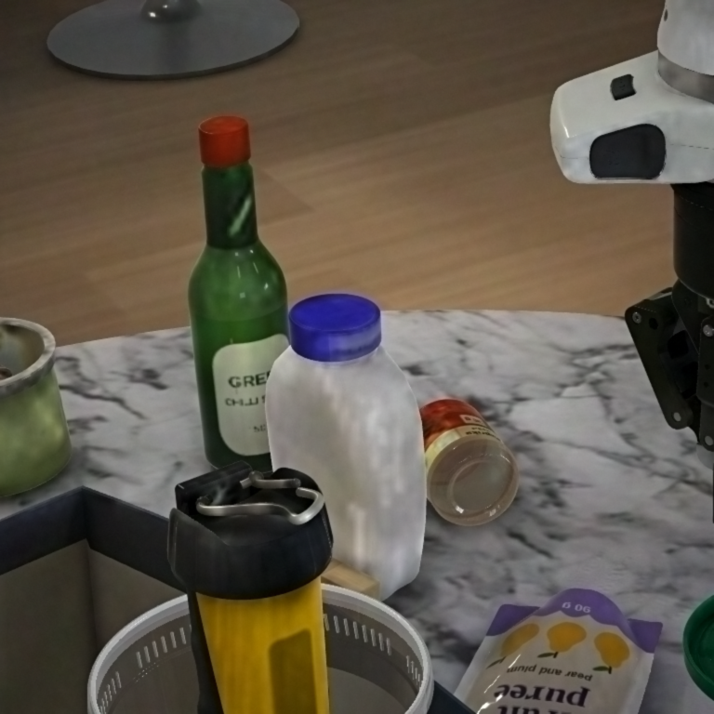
Measured point to point, the spot at (244, 172) and the small jar at (468, 475) are 0.176 m apart.
In camera coordinates, the spot at (446, 434) has a depth of 1.187 m.
The distance between the lens and the small jar at (468, 475) is 1.180 m.
The estimated depth of the spot at (5, 567) from the camera is 0.994 m.
